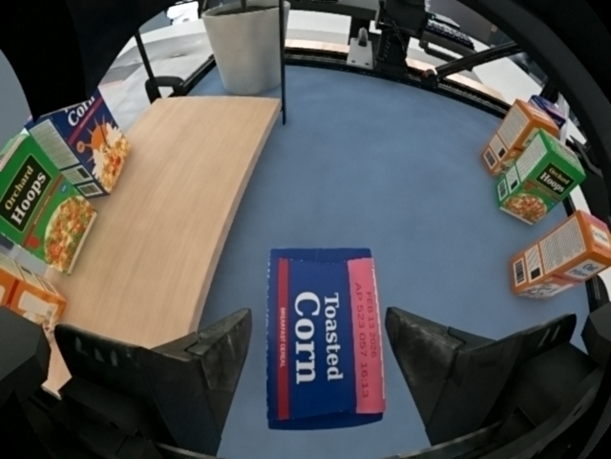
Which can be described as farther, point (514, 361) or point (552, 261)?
point (552, 261)

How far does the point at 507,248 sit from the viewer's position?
0.239 meters

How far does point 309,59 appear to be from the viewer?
405 mm

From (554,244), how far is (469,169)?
173 millimetres

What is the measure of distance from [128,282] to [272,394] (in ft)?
0.528

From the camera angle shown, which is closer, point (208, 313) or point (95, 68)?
point (95, 68)

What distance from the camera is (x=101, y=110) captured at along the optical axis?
0.575 feet

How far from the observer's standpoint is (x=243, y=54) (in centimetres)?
29.1

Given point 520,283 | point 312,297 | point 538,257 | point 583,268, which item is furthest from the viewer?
point 520,283

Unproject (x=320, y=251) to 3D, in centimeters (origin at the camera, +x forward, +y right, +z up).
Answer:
(10.4, 0.6, -0.9)

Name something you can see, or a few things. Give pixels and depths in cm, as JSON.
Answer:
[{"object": "wooden shelf", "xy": [183, 191], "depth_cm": 20.8}, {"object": "keyboard", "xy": [442, 31], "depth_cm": 56.1}, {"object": "green cereal box", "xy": [534, 168], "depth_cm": 19.6}, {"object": "orange cereal box", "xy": [575, 254], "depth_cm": 12.8}, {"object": "blue cereal box", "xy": [327, 312], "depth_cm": 9.0}]

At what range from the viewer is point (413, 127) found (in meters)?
0.335

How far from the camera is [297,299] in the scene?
9.2cm

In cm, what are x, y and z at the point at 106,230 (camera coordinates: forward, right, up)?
(18.6, -19.1, -0.1)

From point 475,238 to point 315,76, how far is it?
37.8 centimetres

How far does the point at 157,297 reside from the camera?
161mm

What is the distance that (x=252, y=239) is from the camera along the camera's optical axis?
237 mm

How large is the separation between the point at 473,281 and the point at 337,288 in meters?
0.209
